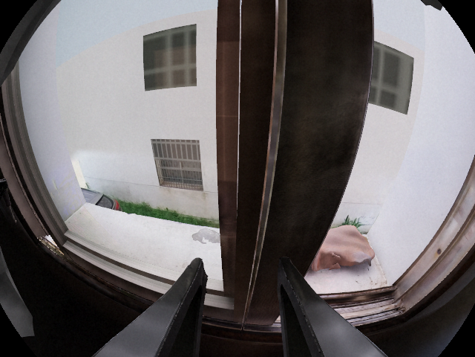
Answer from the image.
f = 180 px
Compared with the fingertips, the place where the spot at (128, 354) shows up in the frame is lower.
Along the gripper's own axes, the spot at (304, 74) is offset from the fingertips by 2.5 centimeters to the right, 9.2 centimeters up and 1.6 centimeters forward.
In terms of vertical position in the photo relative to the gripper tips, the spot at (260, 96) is further up.
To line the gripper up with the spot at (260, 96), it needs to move 0.7 centimeters to the right.
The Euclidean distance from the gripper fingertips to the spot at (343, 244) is 36.9 centimeters.
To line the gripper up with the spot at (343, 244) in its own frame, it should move 23.5 centimeters to the right and 21.0 centimeters down.
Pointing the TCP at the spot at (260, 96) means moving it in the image up.
